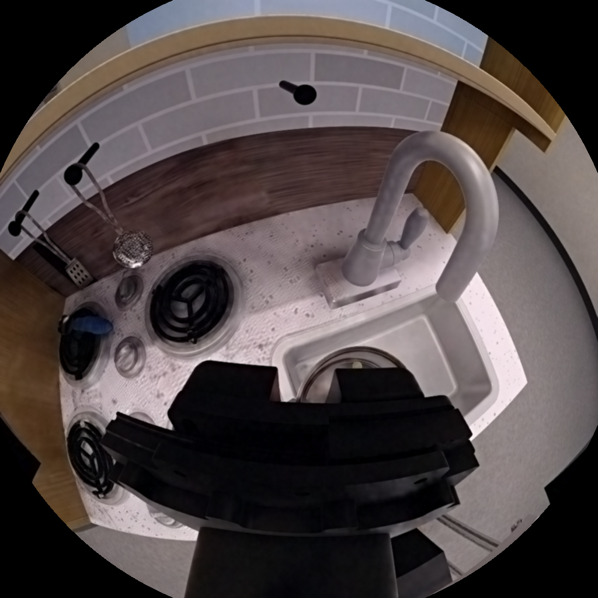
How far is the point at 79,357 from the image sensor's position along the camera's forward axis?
19.4cm

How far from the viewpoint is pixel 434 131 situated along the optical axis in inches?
3.20

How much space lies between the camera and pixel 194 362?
21.7cm

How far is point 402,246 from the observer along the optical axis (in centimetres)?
22.3

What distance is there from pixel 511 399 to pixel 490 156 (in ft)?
1.065

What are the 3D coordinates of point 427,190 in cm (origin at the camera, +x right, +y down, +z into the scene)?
(22.0, -18.5, 30.8)

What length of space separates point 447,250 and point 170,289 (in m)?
0.391

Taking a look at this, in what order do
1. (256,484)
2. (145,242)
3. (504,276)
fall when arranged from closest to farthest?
(256,484)
(145,242)
(504,276)

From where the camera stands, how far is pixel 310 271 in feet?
0.876

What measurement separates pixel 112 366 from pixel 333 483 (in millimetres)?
313

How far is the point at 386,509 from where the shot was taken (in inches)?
1.08

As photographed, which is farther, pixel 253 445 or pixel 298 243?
pixel 298 243

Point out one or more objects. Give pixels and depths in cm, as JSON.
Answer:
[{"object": "grey hanging slotted turner", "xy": [68, 268], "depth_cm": 17.0}, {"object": "tap lever", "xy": [414, 223], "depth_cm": 18.8}, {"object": "silver hanging skimmer ladle", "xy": [121, 231], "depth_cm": 16.9}, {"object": "tap spout", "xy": [482, 194], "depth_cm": 7.0}, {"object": "stove knob", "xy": [121, 359], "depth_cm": 19.7}, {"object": "blue utensil", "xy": [85, 326], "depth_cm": 19.8}]

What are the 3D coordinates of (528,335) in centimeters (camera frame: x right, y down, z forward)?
(141.0, 22.4, 83.7)

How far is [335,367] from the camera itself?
0.599 ft

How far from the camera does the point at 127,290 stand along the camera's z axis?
24.2 cm

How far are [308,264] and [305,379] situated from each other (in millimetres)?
156

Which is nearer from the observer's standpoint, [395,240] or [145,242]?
[145,242]
